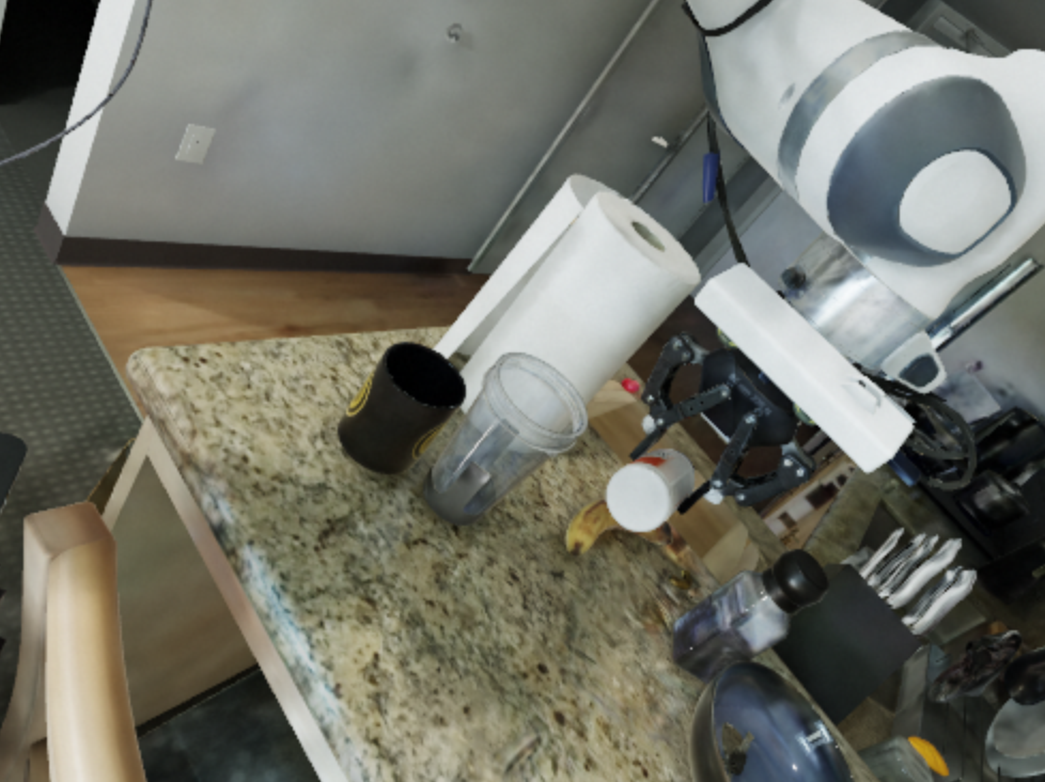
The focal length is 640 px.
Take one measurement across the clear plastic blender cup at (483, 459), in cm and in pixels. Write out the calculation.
Physical span ≈ 17.7 cm
Edges: (436, 514), (561, 371)
Apparent span = sqrt((561 - 436)^2 + (514 - 371)^2) = 190 px
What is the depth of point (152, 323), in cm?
176.4
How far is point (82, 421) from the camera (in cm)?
146.0
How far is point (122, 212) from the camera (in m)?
1.72
